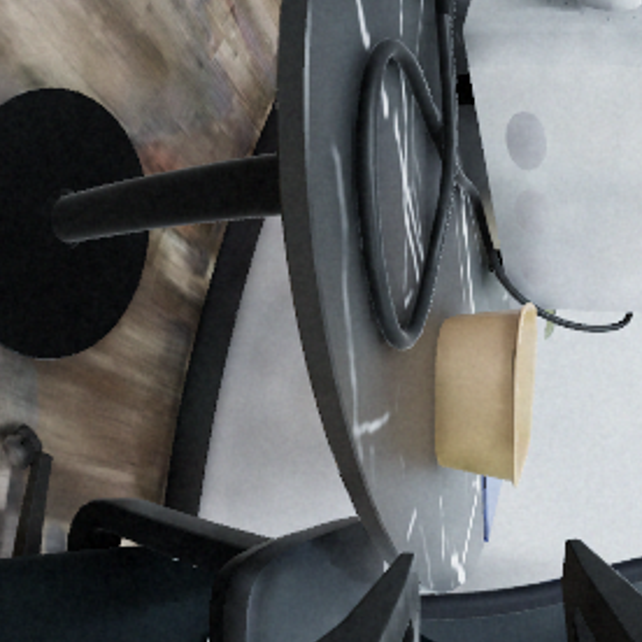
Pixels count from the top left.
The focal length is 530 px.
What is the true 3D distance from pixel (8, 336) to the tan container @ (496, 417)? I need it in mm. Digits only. 749
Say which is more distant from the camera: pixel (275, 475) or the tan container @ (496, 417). pixel (275, 475)
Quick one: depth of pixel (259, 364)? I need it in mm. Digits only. 1087
